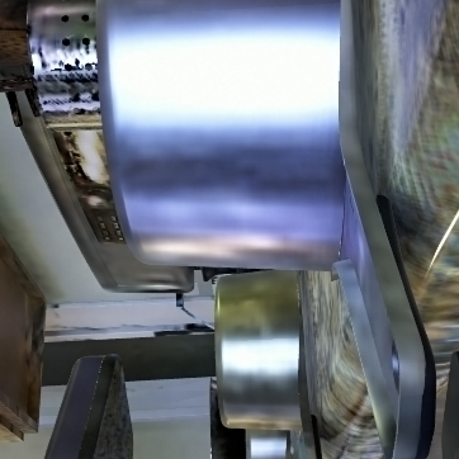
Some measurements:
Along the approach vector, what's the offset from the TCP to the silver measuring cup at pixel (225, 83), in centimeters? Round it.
Looking down the gripper's axis, the fingertips are behind the silver measuring cup at pixel (225, 83) by 5cm.
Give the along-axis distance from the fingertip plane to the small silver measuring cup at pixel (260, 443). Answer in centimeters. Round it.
The axial distance from the jaws to the small silver measuring cup at pixel (260, 443) is 23cm.
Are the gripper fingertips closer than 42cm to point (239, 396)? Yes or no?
yes
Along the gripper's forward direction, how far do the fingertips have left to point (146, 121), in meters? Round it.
Measured along the approach axis, the fingertips are short of point (146, 121) by 0.05m.
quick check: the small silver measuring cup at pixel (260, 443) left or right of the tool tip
To grasp the small silver measuring cup at pixel (260, 443), the jaws have to slide left.
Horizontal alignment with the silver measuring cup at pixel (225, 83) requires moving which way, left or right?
To reach the silver measuring cup at pixel (225, 83), the hand has to go left.
